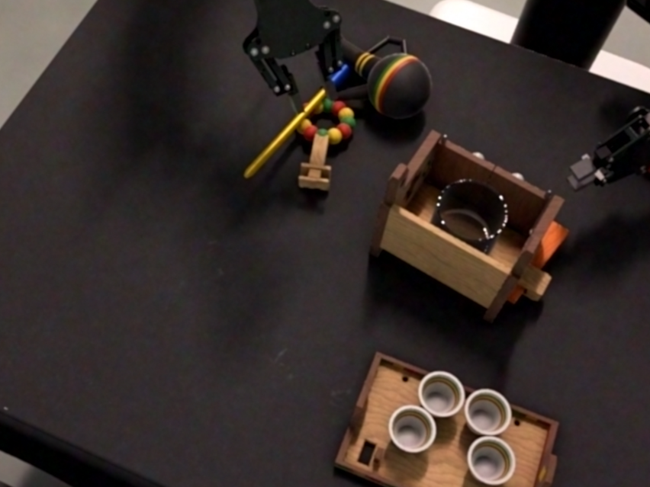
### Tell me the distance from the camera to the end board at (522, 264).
0.699m

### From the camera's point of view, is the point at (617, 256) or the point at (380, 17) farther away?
The point at (380, 17)

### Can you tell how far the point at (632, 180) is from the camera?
0.888m

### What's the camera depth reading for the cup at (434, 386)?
0.746m

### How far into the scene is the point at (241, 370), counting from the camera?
0.762m

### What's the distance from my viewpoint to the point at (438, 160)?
0.796m

